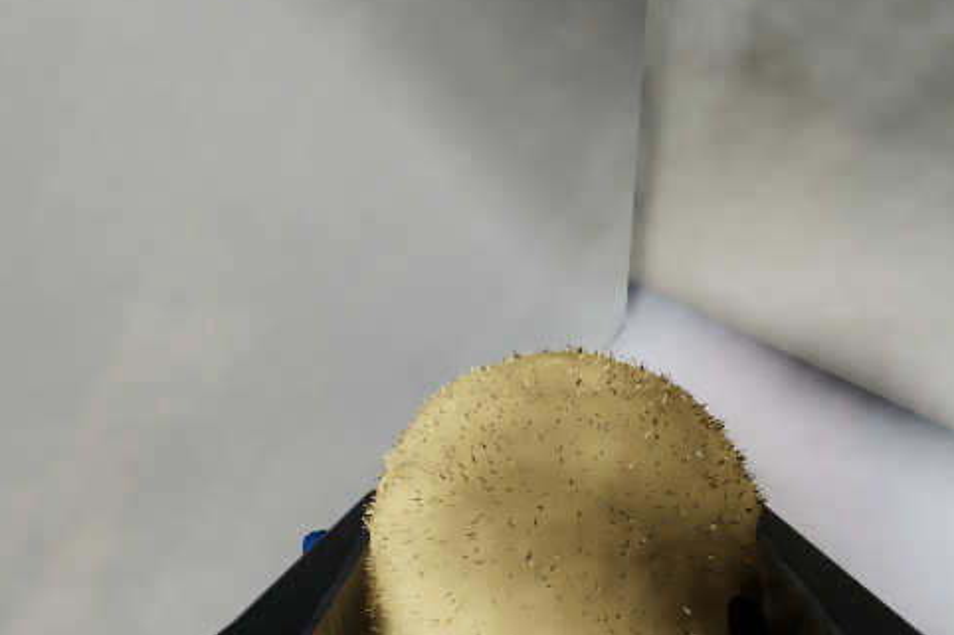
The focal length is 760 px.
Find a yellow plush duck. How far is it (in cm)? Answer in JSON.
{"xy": [618, 548], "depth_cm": 6.7}
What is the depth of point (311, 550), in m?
0.075
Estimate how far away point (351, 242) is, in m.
0.127
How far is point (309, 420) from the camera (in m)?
0.139
